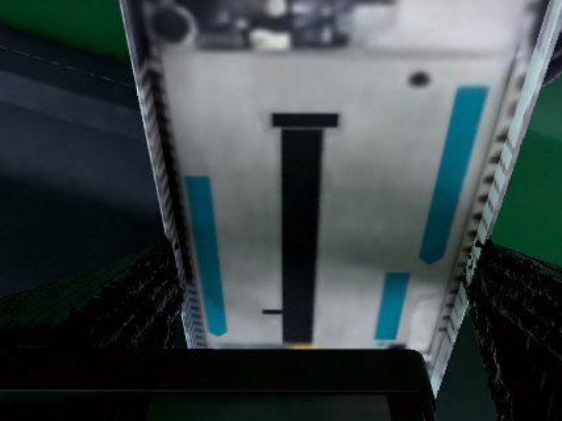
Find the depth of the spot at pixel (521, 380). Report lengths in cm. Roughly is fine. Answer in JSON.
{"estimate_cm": 14}
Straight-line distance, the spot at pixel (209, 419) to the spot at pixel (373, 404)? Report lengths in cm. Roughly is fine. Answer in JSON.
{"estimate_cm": 2}
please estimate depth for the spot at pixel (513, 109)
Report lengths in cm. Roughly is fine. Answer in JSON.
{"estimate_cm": 13}
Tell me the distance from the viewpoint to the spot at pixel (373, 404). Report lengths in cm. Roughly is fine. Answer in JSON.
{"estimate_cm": 8}
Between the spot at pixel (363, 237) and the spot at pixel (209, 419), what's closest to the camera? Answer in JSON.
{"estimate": "spot at pixel (209, 419)"}
